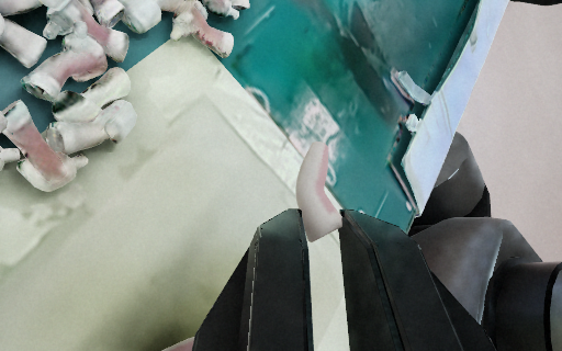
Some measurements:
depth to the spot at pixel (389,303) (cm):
6
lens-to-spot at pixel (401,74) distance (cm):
23
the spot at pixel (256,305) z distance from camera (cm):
6
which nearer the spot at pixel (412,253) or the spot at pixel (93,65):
spot at pixel (412,253)
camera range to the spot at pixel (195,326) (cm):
14
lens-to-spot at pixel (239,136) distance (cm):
16
